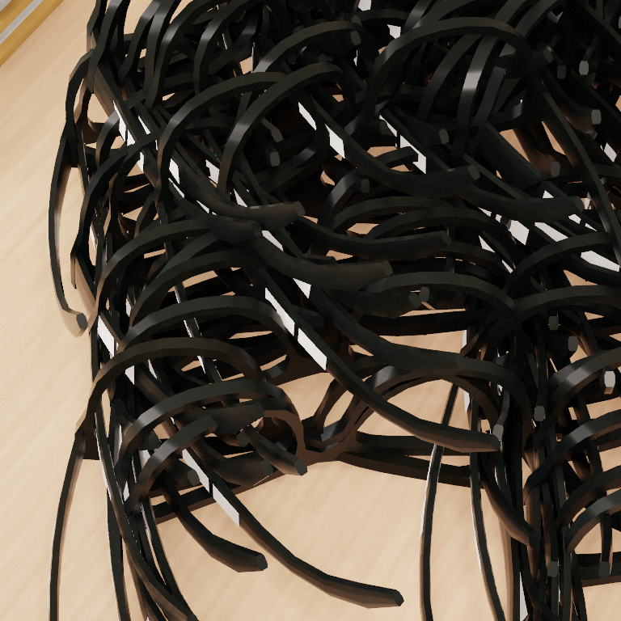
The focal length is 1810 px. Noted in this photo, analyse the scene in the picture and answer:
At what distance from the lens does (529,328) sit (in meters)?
0.636

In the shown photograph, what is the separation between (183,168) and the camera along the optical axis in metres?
0.626

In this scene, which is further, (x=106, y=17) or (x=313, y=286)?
(x=106, y=17)

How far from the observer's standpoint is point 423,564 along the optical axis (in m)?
0.590

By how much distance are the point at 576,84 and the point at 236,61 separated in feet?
0.425

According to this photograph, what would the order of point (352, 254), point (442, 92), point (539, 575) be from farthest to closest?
1. point (442, 92)
2. point (352, 254)
3. point (539, 575)

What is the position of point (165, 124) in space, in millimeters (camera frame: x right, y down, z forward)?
(-52, -66, 644)

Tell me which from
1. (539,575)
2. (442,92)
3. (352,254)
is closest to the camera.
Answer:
(539,575)

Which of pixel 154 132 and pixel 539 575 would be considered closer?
pixel 539 575

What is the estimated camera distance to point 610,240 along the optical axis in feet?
1.990

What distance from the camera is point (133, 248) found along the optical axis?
60.6 centimetres

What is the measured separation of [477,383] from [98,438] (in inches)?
4.98

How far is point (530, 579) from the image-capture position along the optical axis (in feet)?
1.888

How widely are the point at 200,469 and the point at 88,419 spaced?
40 millimetres

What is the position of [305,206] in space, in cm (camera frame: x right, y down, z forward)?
(-0.2, -4.0, 69.5)

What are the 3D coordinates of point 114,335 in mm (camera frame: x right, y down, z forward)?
(-66, 8, 612)

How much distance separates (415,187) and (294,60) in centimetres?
9.2

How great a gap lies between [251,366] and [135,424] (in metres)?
0.043

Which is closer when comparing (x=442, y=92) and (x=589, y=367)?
(x=589, y=367)

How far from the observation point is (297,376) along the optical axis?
624 mm

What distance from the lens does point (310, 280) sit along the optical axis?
23.14 inches

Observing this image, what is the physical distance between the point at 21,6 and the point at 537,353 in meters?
0.280

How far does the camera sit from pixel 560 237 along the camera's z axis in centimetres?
62.4
